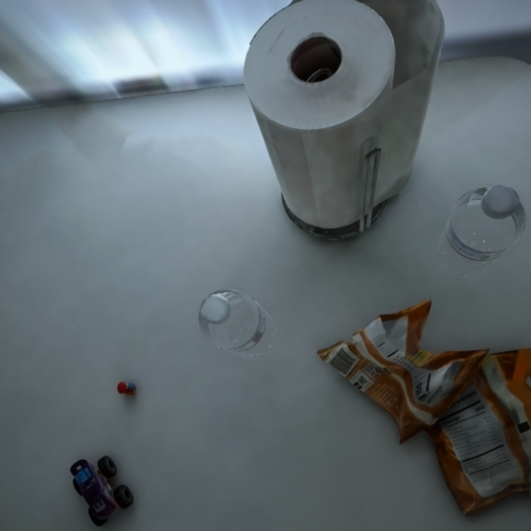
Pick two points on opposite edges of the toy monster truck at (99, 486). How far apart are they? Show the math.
Actual span ≈ 7.1 cm
Opposite edges: (83, 459), (114, 510)
Apparent span = √((114 - 83)² + (510 - 459)²) = 60 px
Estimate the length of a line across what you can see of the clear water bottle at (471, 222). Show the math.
Actual span ≈ 6.7 cm
Opposite edges: (454, 205), (503, 254)
Apparent span = √((503 - 454)² + (254 - 205)²) = 69 px
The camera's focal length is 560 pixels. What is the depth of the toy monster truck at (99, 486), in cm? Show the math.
Depth = focal length · actual span / apparent span = 560 · 7.1 / 60 = 66.3 cm
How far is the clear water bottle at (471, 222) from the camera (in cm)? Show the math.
Depth = focal length · actual span / apparent span = 560 · 6.7 / 69 = 54.4 cm
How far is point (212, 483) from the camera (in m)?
0.685
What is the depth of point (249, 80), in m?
0.476
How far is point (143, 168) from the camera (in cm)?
81.1
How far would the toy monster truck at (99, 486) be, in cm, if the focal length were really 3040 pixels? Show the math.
Depth = focal length · actual span / apparent span = 3040 · 7.1 / 60 = 359.7 cm
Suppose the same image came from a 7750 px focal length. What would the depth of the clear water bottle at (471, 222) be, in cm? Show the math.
Depth = focal length · actual span / apparent span = 7750 · 6.7 / 69 = 752.5 cm
